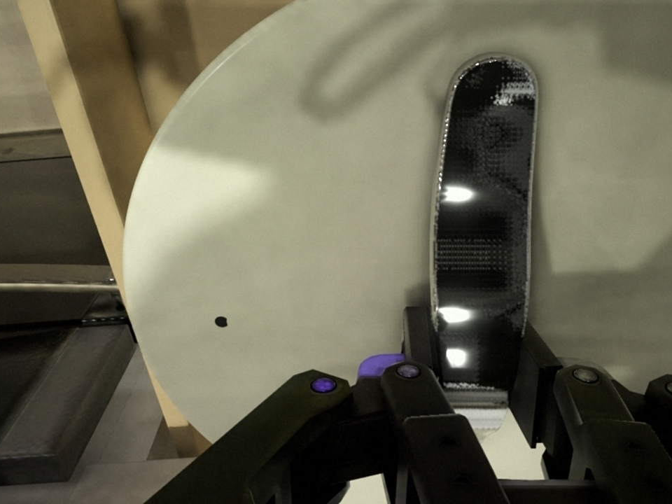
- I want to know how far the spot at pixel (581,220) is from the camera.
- 0.148 metres.
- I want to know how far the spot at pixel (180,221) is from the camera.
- 0.156 metres.
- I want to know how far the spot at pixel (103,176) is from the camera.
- 0.283 metres.
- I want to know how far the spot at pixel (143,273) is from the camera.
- 0.166 metres.
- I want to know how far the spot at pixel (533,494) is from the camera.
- 0.092 metres.
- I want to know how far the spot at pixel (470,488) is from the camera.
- 0.082 metres.
